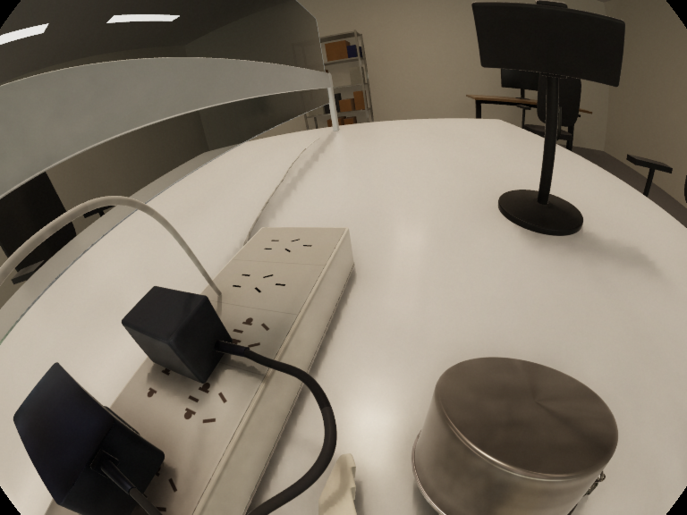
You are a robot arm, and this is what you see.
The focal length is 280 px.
Tell me the distance from the viewpoint to the point at column 235, row 235.
Answer: About 331 mm
Which is nearer in depth, the black plug seen at column 165, row 326 or the metal bowl seen at column 552, row 434?
Answer: The metal bowl
Using depth, how far is the black power adapter seen at column 108, row 457 from the point at column 383, row 429?
Answer: About 121 mm
Tell me which of the black power adapter seen at column 108, row 457 and the point at column 290, row 301 sits nearer to the lens.
Answer: The black power adapter seen at column 108, row 457
Calculate the distance from the metal bowl seen at column 552, row 434 to the black plug seen at column 165, row 326.
Answer: About 149 mm
Is the camera closer to the point at column 572, row 289 than to the point at column 123, row 253?
Answer: Yes
I'd like to know the distance between the point at column 123, row 253 and the point at column 509, row 400.
Answer: About 491 mm
